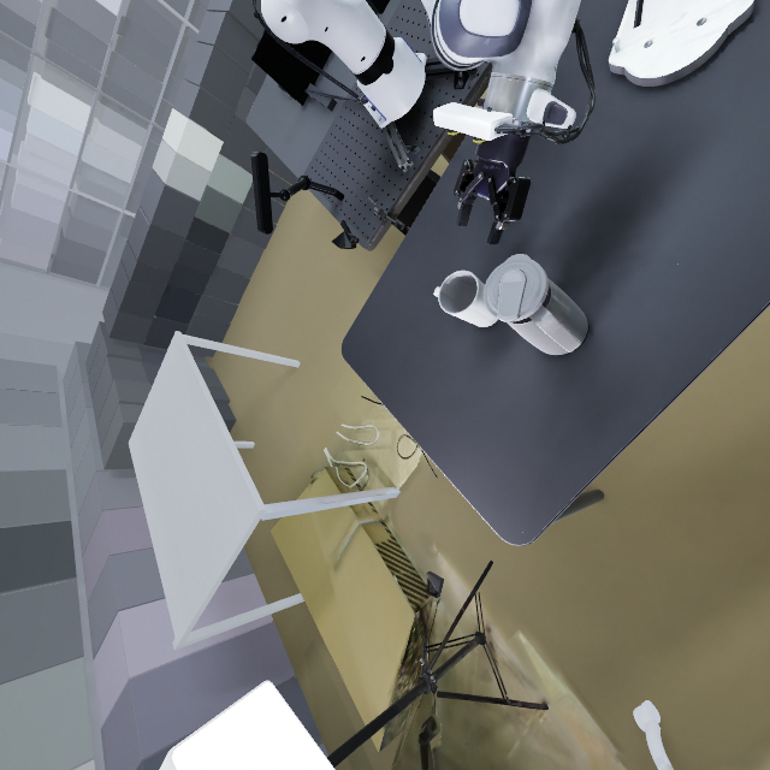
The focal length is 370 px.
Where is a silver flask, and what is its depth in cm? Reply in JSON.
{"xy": [555, 333], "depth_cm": 50.5}
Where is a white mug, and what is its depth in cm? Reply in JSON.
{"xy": [467, 301], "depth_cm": 78.0}
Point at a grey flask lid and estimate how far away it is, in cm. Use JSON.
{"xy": [522, 285], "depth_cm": 49.3}
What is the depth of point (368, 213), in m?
1.058
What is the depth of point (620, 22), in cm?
68.9
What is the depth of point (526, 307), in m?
0.490
